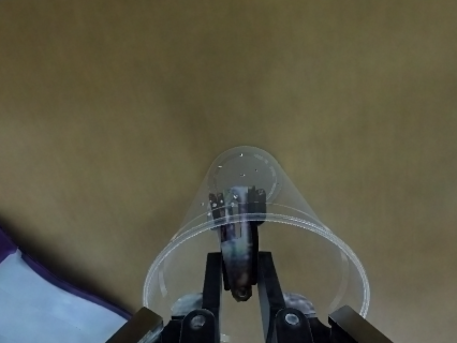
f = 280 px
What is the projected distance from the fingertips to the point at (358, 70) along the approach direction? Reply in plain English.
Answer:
7.8 cm along the approach axis.
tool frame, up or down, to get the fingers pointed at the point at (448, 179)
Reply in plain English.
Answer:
It's up in the gripper's frame.
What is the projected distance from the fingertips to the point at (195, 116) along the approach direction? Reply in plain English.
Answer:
8.2 cm along the approach axis.
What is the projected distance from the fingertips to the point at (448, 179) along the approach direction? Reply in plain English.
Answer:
8.5 cm along the approach axis.
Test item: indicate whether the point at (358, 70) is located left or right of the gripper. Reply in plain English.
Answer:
Easy: right.
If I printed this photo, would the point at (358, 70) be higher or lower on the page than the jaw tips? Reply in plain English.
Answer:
In the photo, the point at (358, 70) appears higher than the jaw tips.
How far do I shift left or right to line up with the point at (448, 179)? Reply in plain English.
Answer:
17.1 cm right, roughly.
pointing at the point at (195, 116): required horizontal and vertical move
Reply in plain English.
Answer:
Slide 3.1 cm left and 6.7 cm up.
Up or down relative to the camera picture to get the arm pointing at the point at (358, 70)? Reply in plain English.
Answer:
Go up to aim at the point at (358, 70).
